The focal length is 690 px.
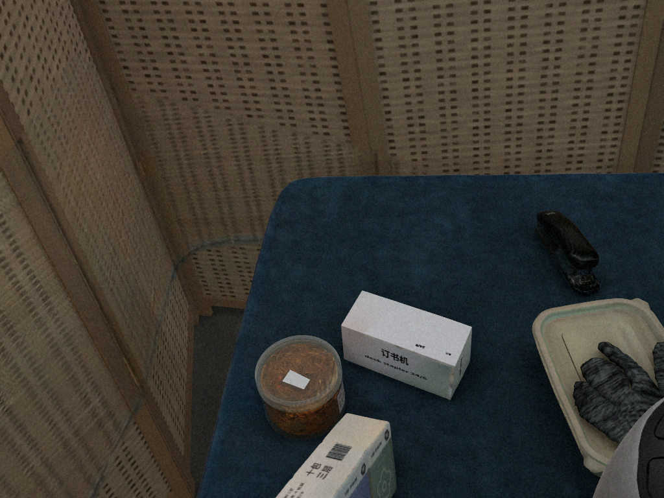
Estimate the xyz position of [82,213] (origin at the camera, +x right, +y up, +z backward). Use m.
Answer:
(-0.388, 0.055, -1.068)

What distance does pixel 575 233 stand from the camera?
31.74 inches

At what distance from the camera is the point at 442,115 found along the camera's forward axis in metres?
1.29

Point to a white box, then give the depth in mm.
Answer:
[406, 343], 696 mm

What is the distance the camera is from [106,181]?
1238mm

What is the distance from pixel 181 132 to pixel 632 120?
887mm

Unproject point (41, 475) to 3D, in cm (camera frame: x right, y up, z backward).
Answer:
(-45.6, -35.6, -107.9)

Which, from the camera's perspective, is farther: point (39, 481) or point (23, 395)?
point (39, 481)

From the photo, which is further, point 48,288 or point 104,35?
point 104,35

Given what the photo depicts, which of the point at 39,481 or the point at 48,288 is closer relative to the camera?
the point at 48,288

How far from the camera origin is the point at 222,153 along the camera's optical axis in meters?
1.44

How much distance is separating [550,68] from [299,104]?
0.46 m

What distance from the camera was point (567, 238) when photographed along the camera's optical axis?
2.626 ft

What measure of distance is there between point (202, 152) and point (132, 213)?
0.647ft

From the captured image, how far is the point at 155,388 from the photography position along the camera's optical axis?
1.32 m

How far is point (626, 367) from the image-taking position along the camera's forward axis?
621 millimetres

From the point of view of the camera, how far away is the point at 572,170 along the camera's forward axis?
1.38 m

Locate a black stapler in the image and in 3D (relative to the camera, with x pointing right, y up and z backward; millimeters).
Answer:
(562, 246), at (268, 3, -800)

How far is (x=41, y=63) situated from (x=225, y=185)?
1.806ft
